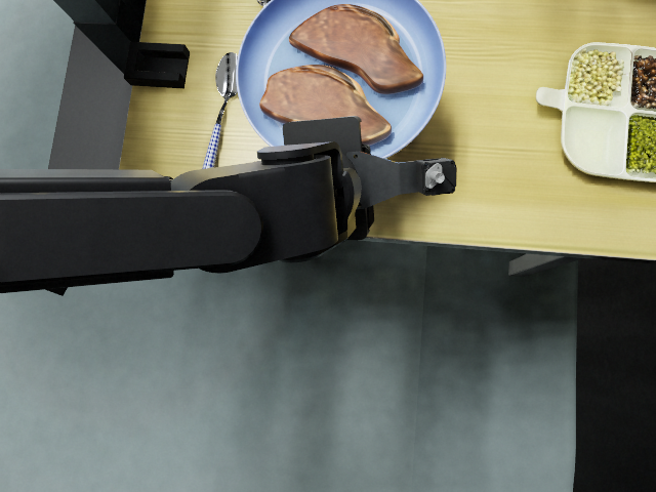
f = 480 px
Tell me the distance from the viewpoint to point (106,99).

About 47.7 in

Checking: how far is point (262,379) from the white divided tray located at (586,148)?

About 39.3 in

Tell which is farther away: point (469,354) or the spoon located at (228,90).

Point (469,354)

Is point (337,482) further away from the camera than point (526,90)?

Yes

